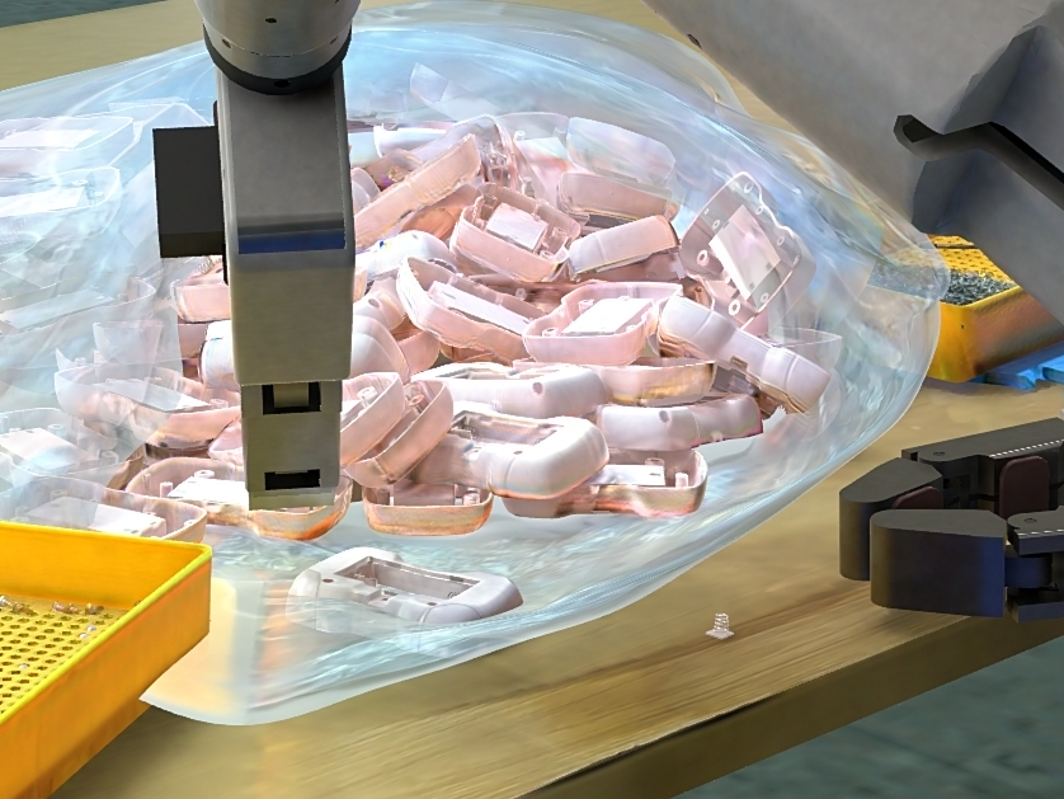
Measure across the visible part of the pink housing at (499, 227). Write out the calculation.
Real size: about 5.7 cm
Edge pixels: (463, 210), (568, 259)
Size in pixels = sqrt((568 - 463)^2 + (259 - 210)^2) = 116 px
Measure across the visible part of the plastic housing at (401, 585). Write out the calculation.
Real size: about 8.4 cm
Edge pixels: (311, 566), (510, 609)
Size in pixels = sqrt((510 - 311)^2 + (609 - 566)^2) = 204 px
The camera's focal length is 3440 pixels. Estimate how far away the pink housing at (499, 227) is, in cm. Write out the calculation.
Depth = focal length * real size / size in pixels = 3440 * 5.7 / 116 = 169.0 cm
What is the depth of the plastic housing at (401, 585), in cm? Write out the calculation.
Depth = focal length * real size / size in pixels = 3440 * 8.4 / 204 = 141.6 cm
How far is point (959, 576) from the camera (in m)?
1.306
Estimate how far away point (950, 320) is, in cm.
163.3
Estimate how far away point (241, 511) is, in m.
1.421
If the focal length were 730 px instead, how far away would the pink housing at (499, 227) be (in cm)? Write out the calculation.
Depth = focal length * real size / size in pixels = 730 * 5.7 / 116 = 35.9 cm
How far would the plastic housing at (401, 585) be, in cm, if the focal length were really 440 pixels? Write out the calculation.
Depth = focal length * real size / size in pixels = 440 * 8.4 / 204 = 18.1 cm
